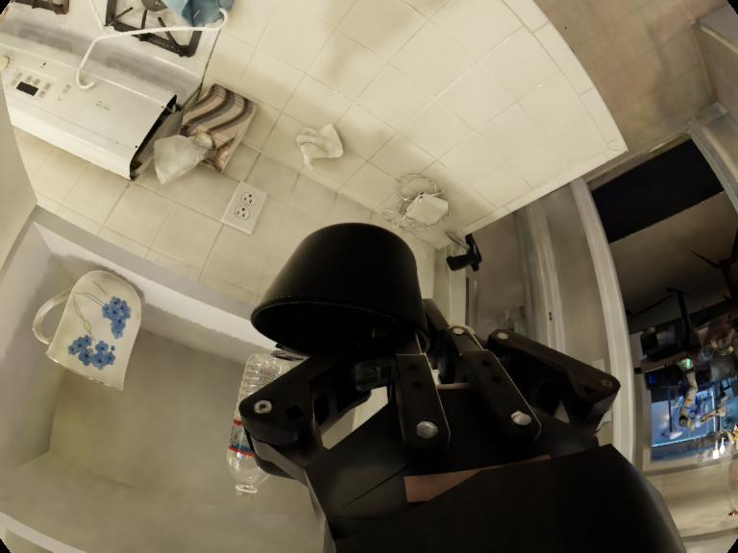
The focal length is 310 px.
Input: Distance of the white clothes hanger seen at (111, 35) from the lens? Reply in plain English.
Output: Depth: 29.1cm.
Input: Looking at this photo, what's the depth of pixel (107, 250)? Reply in plain English.
Output: The depth is 20.7cm.
Input: How far away does the striped tissue box seen at (209, 119) sit from the point where this was shot? Reply in plain English.
Output: Approximately 47.9cm.
Input: For this image, determine the depth of the crumpled sheet seen at (318, 147). Reply in plain English.
Output: Looks like 64.8cm.
Input: How far is the pulled tissue seen at (190, 153) from me, looking through this camera? Reply in plain English.
Output: Roughly 49.2cm from the viewpoint.
Input: What's the z-distance of the grate seen at (162, 44) from the camera? Reply in plain English.
Output: Depth: 41.5cm.
Input: How far do you reckon the white clothes hanger seen at (111, 35) is from the pulled tissue seen at (190, 153)? Reply in plain English.
Output: My estimate is 29.9cm.
Input: From the camera's point of view, which is nearer: the white mug seen at (82, 331) or pixel (480, 13)? Reply in plain English.
Output: The white mug seen at (82, 331) is closest.
